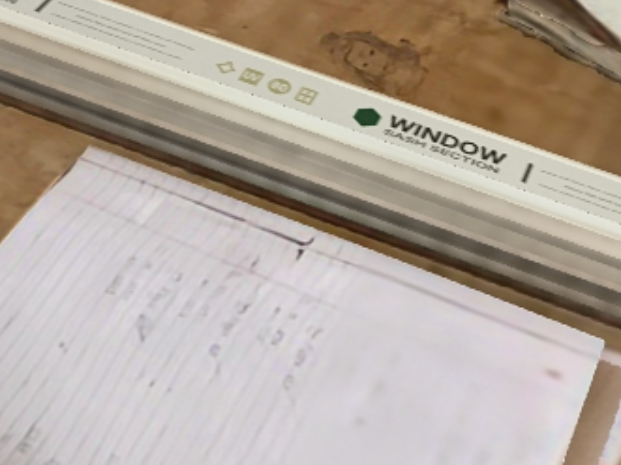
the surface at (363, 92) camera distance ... 60.6 cm
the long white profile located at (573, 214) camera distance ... 55.1 cm
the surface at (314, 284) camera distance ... 54.4 cm
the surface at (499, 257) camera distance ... 58.0 cm
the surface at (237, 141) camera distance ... 61.7 cm
